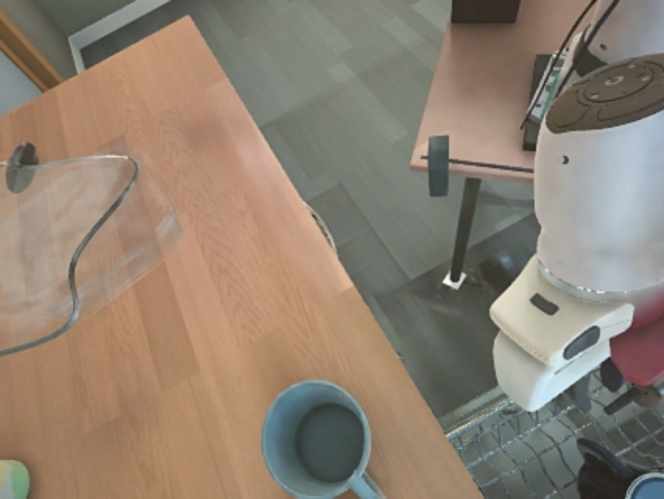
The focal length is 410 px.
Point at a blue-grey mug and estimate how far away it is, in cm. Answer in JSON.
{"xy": [312, 465], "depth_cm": 38.8}
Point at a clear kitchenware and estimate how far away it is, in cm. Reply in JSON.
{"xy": [25, 230], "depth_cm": 53.7}
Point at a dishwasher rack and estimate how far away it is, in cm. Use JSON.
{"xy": [507, 404], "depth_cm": 49.2}
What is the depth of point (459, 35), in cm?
80.2
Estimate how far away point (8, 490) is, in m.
0.42
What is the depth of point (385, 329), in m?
1.35
